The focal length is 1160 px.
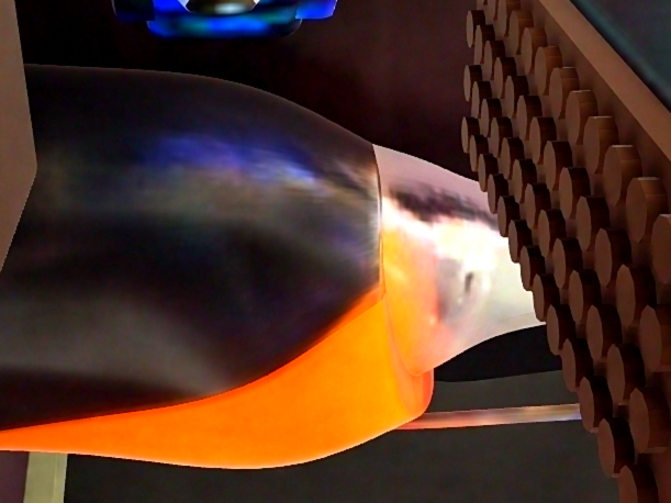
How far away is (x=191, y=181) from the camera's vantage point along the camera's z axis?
137 millimetres

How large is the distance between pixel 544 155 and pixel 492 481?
169.8cm

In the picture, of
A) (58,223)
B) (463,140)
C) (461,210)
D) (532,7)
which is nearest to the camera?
(532,7)

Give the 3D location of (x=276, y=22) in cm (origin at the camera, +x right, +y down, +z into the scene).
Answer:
(-0.6, -2.2, 11.1)

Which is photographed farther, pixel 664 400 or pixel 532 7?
pixel 532 7

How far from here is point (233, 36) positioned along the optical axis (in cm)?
11.4

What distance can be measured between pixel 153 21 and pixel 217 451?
0.059m

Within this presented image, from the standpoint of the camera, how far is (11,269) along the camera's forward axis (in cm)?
13.1

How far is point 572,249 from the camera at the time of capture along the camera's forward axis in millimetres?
71

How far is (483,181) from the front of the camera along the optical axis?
95 millimetres

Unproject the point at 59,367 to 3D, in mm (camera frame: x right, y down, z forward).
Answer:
(-32, 14, 135)

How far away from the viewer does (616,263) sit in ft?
0.202

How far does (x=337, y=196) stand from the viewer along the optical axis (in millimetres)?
144

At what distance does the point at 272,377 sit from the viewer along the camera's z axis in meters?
0.140

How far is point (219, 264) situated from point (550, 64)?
0.070 meters

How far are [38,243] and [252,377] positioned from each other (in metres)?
0.030

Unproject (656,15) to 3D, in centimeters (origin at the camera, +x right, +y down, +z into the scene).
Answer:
(2.0, -1.4, 7.2)

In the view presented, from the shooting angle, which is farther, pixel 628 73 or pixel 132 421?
pixel 132 421

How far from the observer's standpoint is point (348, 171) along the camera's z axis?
14.7 cm

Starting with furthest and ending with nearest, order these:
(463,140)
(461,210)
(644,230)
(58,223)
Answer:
(461,210) > (58,223) > (463,140) > (644,230)

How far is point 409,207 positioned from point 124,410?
0.148 feet
